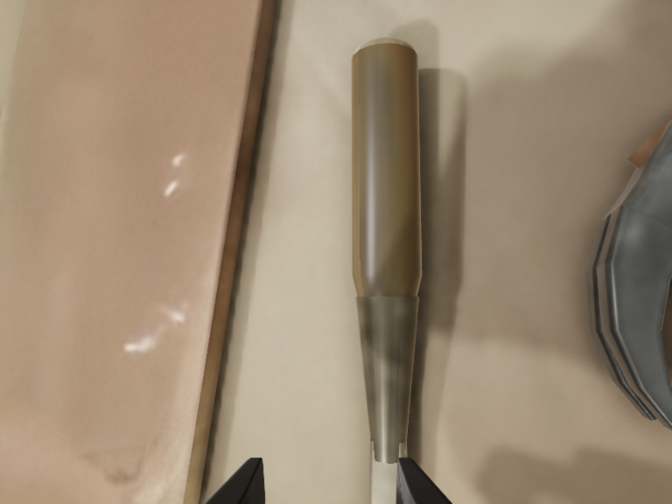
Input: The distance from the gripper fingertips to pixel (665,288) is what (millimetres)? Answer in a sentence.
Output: From the end effector fingertips to pixel (665,288) it is 97 mm.
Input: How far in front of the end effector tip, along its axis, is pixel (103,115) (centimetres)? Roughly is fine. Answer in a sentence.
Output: The gripper's remaining advance to be level with pixel (103,115) is 12 cm.
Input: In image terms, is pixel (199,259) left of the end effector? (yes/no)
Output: Yes.
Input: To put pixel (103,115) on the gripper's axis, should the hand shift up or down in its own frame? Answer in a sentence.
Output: In the gripper's frame, the vertical direction toward pixel (103,115) is up.
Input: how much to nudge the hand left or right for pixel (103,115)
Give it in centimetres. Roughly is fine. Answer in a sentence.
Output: I need to move sideways to line up with pixel (103,115), and the move is 10 cm to the left.
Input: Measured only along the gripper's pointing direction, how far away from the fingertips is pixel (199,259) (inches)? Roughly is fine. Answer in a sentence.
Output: The gripper's remaining advance to be level with pixel (199,259) is 3 in.
